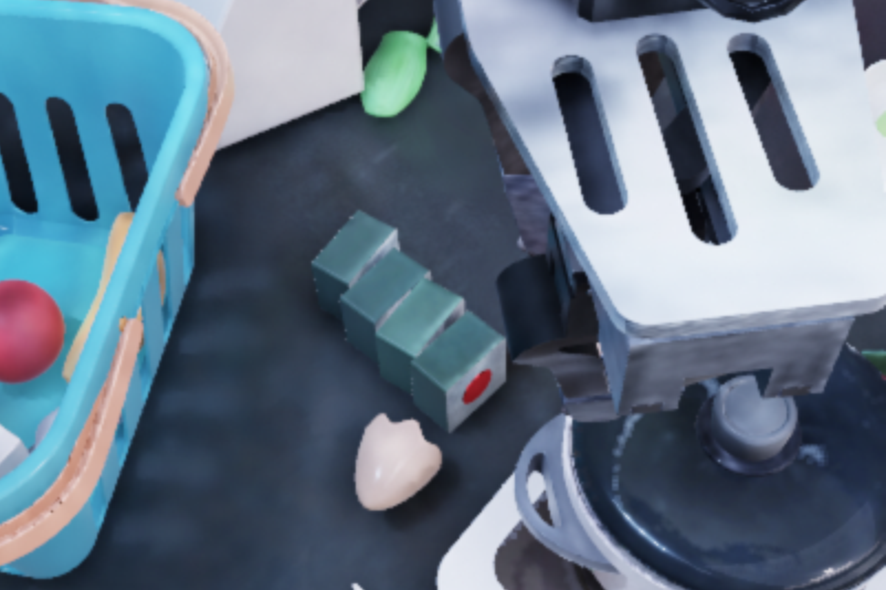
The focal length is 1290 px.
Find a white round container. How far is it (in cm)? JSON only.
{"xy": [551, 443], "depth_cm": 46.2}
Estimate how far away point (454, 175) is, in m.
0.647
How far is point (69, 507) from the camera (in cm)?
43.2
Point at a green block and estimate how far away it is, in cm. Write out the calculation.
Pixel: (398, 275)
Opposite edges: (350, 342), (406, 256)
Span in the image = sqrt((406 - 350)^2 + (342 - 256)^2) = 103 px
Actual span: about 4.8 cm
Depth = focal length * actual span / span in the image = 1290 * 4.8 / 103 = 60.1 cm
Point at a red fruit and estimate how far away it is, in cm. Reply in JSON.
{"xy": [14, 310], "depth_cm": 56.8}
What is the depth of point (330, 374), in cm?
58.8
